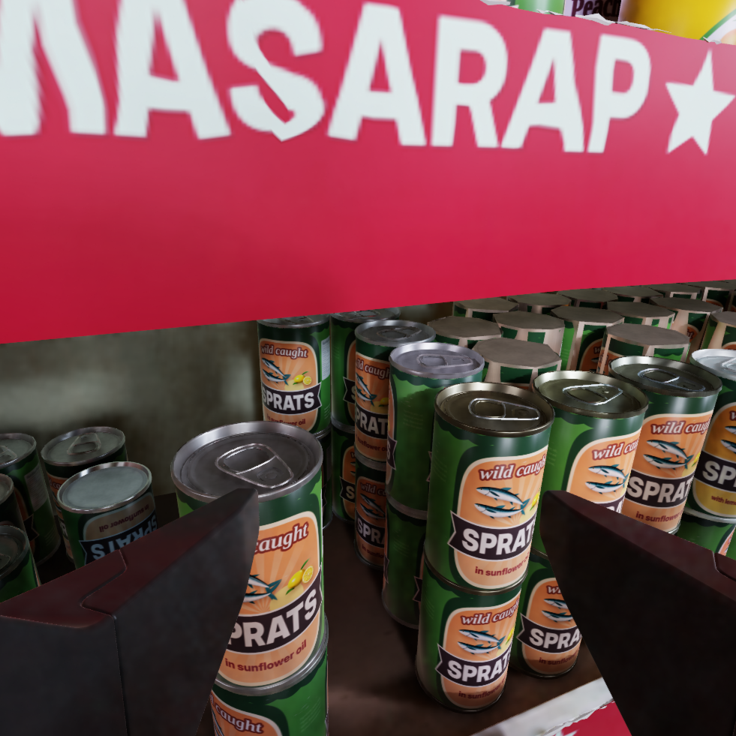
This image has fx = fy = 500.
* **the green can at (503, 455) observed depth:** 20.7 centimetres
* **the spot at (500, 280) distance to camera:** 13.1 centimetres
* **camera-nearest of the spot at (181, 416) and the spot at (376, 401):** the spot at (376, 401)
